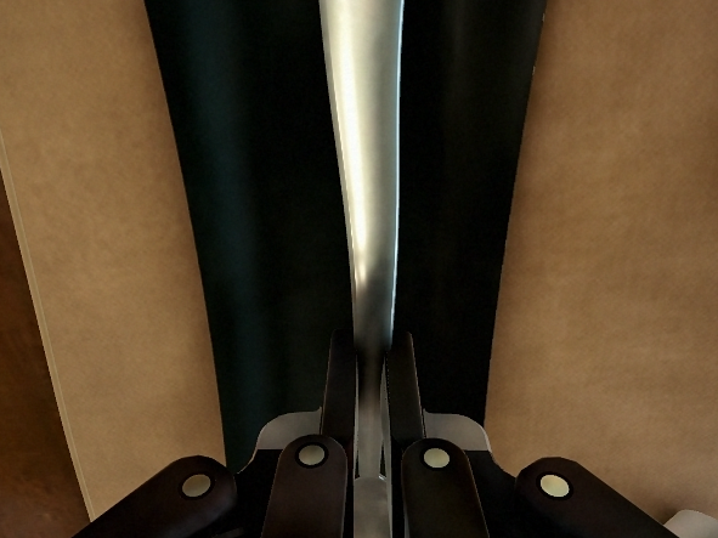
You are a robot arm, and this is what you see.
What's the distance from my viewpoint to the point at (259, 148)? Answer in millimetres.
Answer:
168 mm.
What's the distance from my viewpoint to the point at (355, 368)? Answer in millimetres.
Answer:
115 mm.
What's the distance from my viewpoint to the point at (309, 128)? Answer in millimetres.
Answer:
166 mm.
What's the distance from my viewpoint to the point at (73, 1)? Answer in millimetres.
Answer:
157 mm.
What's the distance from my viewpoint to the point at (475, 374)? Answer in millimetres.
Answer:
198 mm.
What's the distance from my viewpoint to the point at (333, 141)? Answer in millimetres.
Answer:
168 mm.
